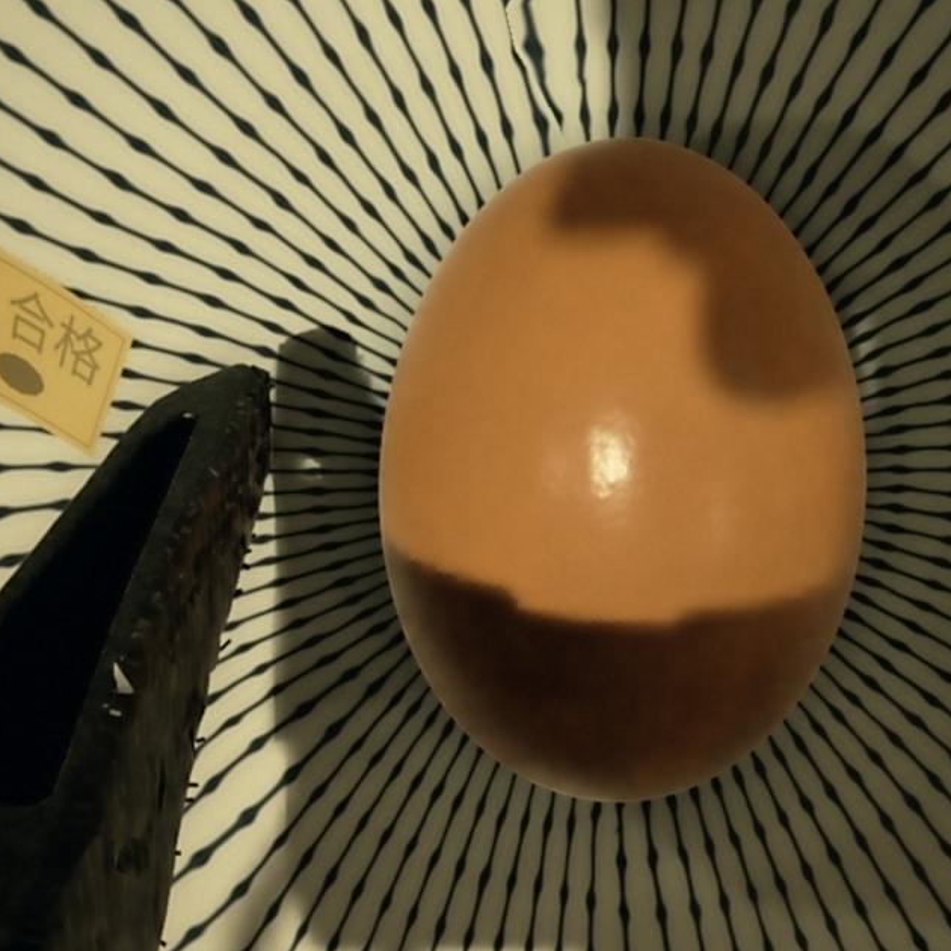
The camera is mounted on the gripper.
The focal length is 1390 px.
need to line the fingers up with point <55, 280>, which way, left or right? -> Left.
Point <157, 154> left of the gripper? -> Yes.
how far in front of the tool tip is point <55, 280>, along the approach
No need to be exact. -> Roughly 2 cm.
